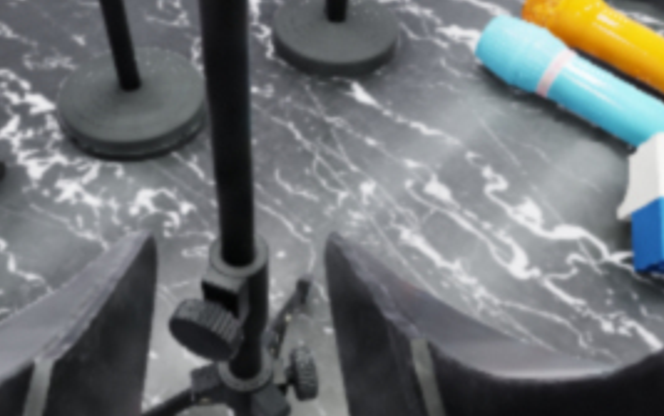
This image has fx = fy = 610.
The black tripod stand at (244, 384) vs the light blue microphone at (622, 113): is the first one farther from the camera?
no
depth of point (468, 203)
429 mm
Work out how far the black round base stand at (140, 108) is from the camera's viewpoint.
432 mm
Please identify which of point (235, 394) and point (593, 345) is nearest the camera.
point (235, 394)
